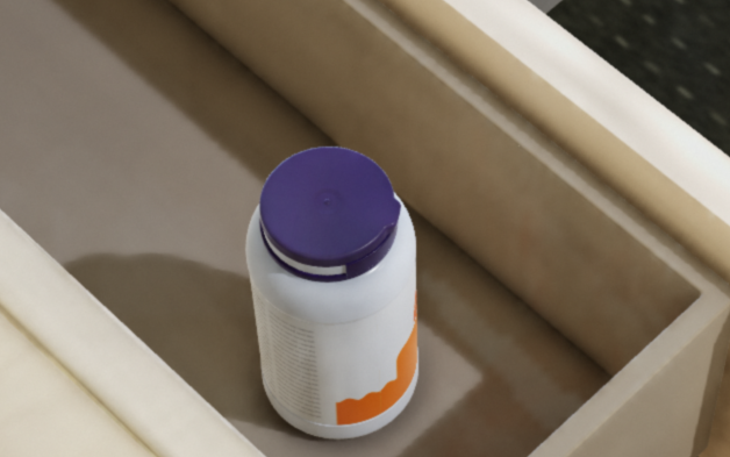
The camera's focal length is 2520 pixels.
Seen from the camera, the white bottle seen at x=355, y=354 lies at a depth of 75.0 cm.
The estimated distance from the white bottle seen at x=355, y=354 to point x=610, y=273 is 8.2 cm.
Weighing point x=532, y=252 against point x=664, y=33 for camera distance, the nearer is point x=532, y=252.
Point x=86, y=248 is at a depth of 83.9 cm.
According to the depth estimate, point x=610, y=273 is 76.1 cm from the camera.
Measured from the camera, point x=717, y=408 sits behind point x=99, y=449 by 14.5 cm.
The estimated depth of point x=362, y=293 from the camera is 72.6 cm.
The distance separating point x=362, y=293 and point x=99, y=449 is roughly 11.2 cm.
